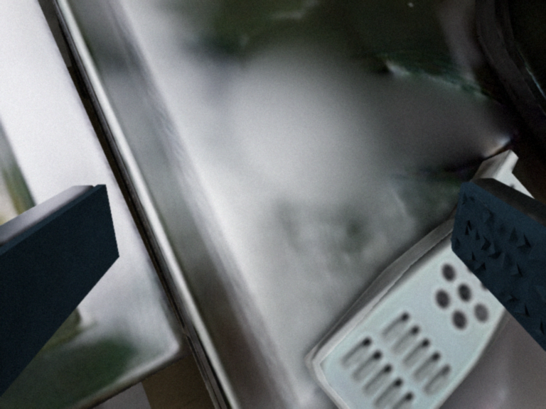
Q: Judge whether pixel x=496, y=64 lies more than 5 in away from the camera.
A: Yes
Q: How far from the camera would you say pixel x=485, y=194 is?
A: 3.2 in
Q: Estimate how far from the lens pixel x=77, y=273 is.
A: 3.1 in
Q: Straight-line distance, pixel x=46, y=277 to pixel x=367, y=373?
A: 5.5 in
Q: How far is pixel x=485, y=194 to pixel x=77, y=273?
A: 3.5 in
